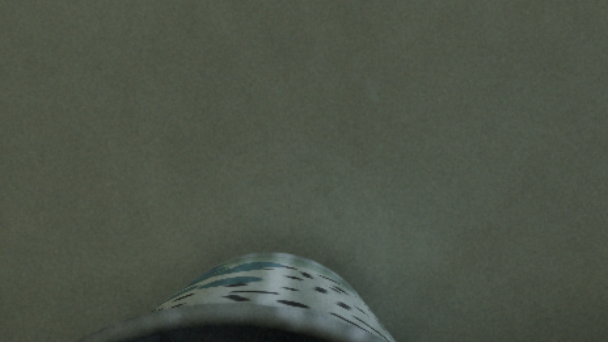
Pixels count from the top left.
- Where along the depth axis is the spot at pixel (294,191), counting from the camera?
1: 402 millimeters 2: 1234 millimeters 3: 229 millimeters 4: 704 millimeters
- 3
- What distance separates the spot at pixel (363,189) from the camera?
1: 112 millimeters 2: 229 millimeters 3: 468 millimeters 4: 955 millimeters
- 2
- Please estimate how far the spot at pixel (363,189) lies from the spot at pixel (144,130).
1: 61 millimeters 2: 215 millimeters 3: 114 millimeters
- 1
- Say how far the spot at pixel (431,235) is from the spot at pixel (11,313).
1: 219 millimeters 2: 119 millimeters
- 2
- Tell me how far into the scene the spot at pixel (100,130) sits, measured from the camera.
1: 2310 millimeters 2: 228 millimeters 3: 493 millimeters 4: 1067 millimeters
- 2
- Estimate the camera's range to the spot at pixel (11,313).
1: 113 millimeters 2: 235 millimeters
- 2
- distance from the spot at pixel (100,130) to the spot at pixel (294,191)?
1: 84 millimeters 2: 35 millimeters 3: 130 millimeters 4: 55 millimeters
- 4
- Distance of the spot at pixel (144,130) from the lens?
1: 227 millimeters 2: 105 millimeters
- 1
